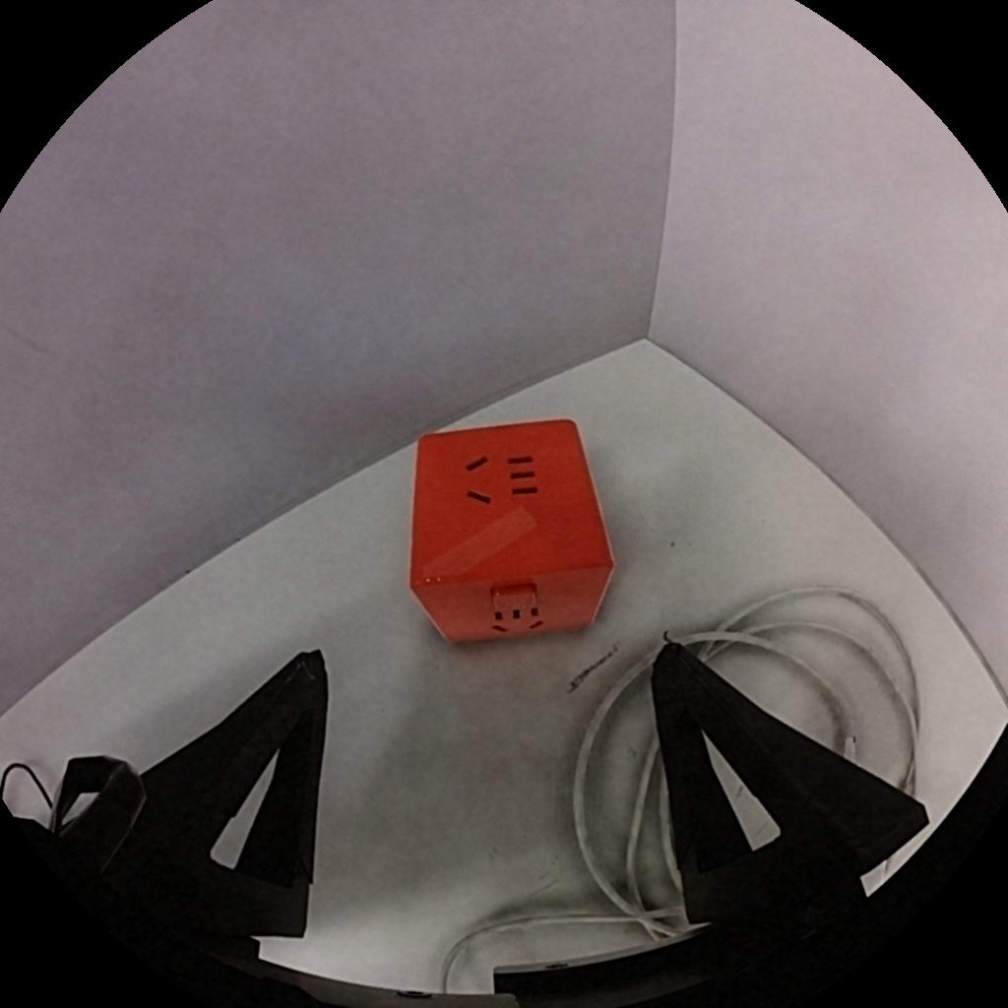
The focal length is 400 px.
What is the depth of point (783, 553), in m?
0.17
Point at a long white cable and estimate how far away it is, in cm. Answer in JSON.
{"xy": [644, 916], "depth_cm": 7.8}
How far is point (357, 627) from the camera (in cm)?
16.2
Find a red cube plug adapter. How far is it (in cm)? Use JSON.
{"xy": [512, 565], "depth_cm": 10.9}
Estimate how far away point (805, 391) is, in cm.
20.2
